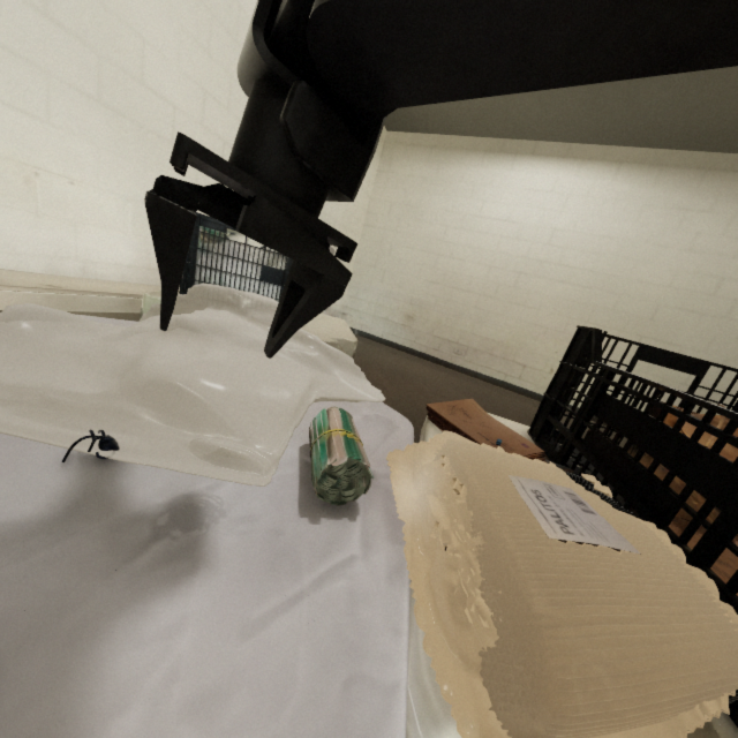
less depth (the surface at [249, 181] vs the black plastic crate near [639, 497])	the surface at [249, 181]
the surface at [685, 533] depth estimate	0.26 m
the surface at [281, 321] depth from viewpoint	0.23 m
the surface at [687, 397]–the surface at [249, 181] distance	0.42 m
farther target (the surface at [687, 397], the surface at [737, 479])	the surface at [687, 397]
the surface at [677, 454] distance from viewpoint	0.29 m
measured depth of the surface at [349, 472]	0.26 m
